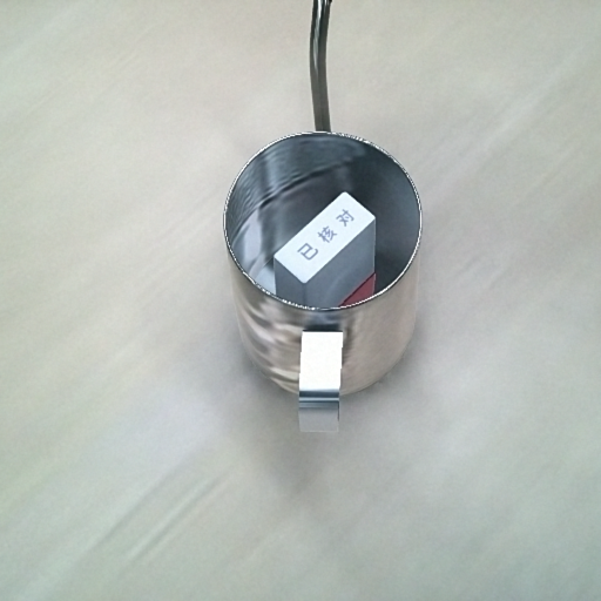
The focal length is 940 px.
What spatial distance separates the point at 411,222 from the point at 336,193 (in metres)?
0.04

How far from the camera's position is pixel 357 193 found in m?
0.34

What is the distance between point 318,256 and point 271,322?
2.6 cm

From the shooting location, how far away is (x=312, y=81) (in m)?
0.34

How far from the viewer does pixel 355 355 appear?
31.5 cm

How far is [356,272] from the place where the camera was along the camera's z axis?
33.1 centimetres

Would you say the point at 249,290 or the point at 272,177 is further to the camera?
the point at 272,177

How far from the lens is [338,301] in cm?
33.7

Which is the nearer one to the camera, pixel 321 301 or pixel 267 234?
pixel 321 301

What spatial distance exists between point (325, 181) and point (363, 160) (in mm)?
24

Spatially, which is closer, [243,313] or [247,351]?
[243,313]

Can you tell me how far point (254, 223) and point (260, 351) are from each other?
4.6cm

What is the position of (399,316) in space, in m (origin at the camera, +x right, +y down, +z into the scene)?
(0.033, 0.005, 0.311)

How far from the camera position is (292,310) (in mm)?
284

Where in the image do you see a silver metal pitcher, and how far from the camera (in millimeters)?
(297, 352), 311 millimeters

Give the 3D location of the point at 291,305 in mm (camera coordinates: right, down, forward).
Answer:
(-3, 2, 281)

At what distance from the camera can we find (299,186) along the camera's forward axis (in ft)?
1.10

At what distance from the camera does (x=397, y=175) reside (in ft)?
1.00
